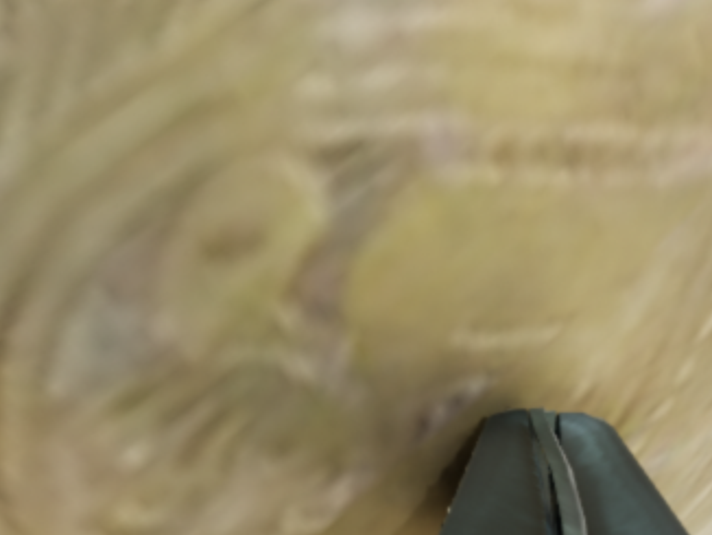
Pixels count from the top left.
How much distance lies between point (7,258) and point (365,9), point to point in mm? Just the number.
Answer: 19
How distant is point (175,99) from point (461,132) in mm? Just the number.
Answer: 16
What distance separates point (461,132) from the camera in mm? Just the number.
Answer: 82
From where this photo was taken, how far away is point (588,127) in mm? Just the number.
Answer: 87
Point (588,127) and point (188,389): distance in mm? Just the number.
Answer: 24
